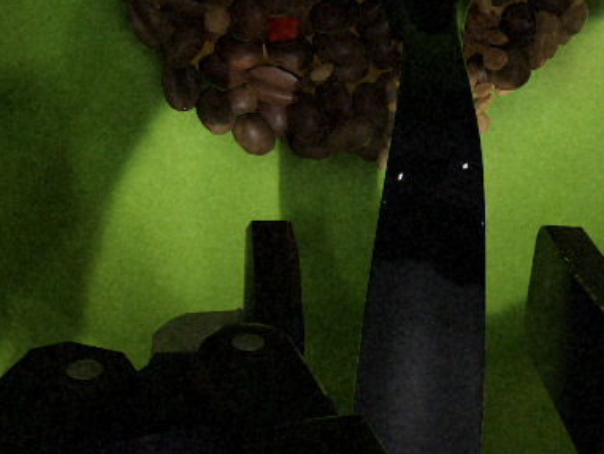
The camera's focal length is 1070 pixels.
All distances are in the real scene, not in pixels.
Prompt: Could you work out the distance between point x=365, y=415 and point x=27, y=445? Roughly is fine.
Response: 3 inches

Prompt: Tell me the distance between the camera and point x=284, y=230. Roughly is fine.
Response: 6 inches

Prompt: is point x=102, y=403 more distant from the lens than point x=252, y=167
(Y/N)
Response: N

